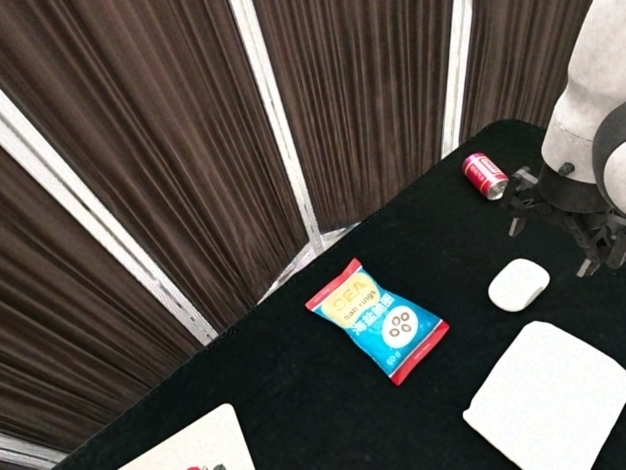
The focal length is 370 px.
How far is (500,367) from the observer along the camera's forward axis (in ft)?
1.665

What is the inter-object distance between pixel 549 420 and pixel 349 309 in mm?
289

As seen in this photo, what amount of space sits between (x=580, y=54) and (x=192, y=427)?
63.9 cm

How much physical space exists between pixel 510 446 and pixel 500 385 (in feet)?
0.237

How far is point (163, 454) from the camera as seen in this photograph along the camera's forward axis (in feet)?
1.753

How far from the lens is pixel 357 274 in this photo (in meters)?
0.642

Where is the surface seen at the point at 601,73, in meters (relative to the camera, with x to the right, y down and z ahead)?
(0.223, -0.124, 0.283)

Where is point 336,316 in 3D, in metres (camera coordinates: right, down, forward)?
(0.038, 0.132, 0.597)

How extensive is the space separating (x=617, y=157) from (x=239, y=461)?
0.541m

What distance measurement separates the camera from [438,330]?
56.5cm

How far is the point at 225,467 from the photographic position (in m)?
0.507

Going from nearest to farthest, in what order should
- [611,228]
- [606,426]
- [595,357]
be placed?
[611,228] < [606,426] < [595,357]

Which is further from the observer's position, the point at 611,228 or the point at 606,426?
the point at 606,426

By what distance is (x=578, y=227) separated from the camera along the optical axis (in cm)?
41.1

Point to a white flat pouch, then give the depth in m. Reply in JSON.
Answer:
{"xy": [536, 428], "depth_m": 0.451}

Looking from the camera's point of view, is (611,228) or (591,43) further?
(611,228)

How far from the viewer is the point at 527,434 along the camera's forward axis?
448 mm

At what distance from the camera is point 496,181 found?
674 millimetres

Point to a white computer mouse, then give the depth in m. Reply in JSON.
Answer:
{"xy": [518, 289], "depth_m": 0.555}

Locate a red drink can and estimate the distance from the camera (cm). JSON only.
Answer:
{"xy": [486, 180], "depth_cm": 68.7}
